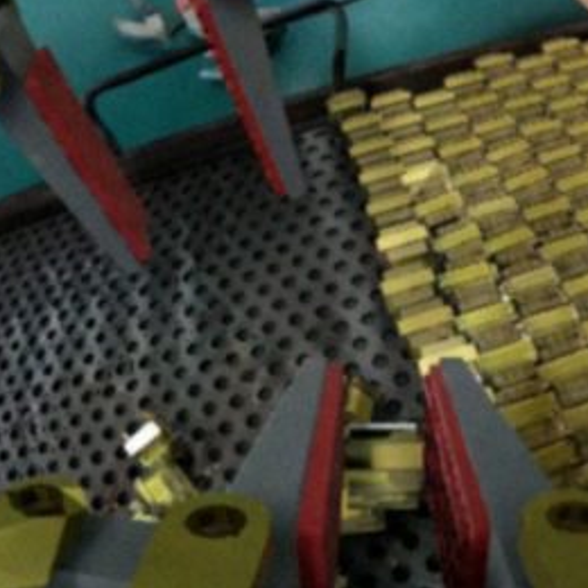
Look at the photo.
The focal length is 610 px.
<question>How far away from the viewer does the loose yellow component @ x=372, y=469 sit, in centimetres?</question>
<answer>11.6 centimetres.</answer>
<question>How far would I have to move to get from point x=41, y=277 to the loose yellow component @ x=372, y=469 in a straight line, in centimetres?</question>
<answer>20.8 centimetres.</answer>
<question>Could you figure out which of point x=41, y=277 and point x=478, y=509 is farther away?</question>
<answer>Point x=41, y=277.</answer>
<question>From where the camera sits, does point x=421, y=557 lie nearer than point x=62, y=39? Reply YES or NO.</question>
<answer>YES.</answer>
